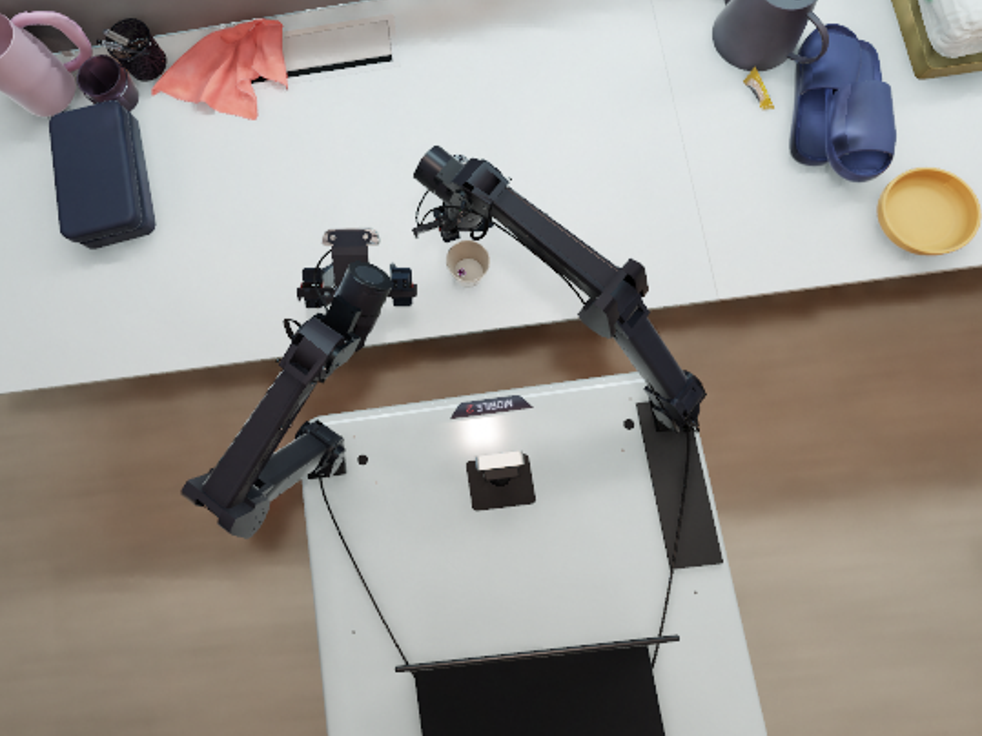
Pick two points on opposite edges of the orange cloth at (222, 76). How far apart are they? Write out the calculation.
Physical span: about 17.6 cm
Opposite edges: (214, 109), (235, 25)
Apparent span = sqrt((235 - 214)^2 + (109 - 25)^2) = 87 px
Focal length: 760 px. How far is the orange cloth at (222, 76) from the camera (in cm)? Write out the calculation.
Depth = focal length * physical span / apparent span = 760 * 17.6 / 87 = 153.7 cm
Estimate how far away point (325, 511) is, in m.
1.336
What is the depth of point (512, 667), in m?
1.227
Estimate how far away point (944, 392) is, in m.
1.950
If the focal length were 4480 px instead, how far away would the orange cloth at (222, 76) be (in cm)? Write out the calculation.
Depth = focal length * physical span / apparent span = 4480 * 17.6 / 87 = 906.3 cm
